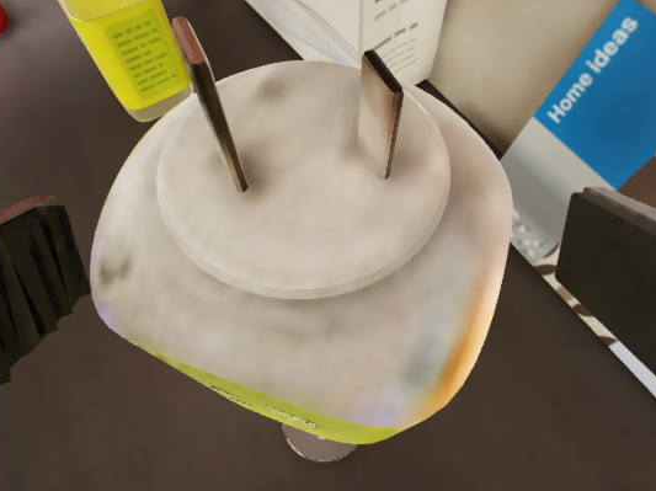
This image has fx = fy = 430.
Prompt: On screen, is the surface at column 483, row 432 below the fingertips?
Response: Yes.

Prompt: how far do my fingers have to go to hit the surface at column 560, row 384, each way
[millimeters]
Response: 130 mm right, 135 mm down and 108 mm forward from the fingertips.

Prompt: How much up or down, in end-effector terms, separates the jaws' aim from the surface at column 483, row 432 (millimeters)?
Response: Nudge it 151 mm down.

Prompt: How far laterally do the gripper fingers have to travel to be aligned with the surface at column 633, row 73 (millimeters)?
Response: 144 mm right, roughly.

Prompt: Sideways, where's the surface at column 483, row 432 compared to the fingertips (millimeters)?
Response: 81 mm right, approximately.

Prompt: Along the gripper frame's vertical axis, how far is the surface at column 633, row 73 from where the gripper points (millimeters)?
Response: 28 mm up.

